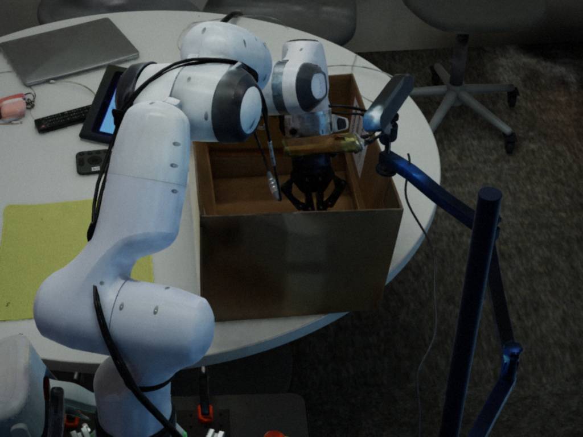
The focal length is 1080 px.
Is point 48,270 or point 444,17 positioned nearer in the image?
point 48,270

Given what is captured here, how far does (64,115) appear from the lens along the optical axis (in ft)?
8.59

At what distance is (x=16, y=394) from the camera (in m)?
1.60

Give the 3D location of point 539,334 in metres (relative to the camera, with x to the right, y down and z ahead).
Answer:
(0.712, 0.335, 3.112)

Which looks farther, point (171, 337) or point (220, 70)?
point (220, 70)

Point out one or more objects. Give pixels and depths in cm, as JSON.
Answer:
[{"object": "chair", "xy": [518, 11], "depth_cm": 346.7}, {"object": "silver laptop", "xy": [53, 49], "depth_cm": 285.6}, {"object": "black remote control", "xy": [57, 120], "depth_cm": 260.1}, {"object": "pink pouch", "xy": [11, 109], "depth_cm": 261.9}]

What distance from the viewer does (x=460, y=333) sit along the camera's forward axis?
1.14 m

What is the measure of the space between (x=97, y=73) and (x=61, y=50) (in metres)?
0.13

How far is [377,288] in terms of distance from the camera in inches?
82.51

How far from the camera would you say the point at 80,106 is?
8.797ft

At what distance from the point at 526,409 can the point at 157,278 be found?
47.28 inches

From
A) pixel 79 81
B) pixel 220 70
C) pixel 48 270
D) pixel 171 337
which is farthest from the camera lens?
pixel 79 81

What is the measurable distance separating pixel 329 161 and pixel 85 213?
61.4 centimetres

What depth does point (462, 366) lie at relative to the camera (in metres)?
1.17

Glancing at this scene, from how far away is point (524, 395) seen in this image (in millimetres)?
2930

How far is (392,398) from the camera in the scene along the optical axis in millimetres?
2912

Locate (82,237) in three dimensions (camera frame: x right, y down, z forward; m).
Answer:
(-0.441, 0.040, 2.284)

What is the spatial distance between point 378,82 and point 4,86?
95.3 centimetres
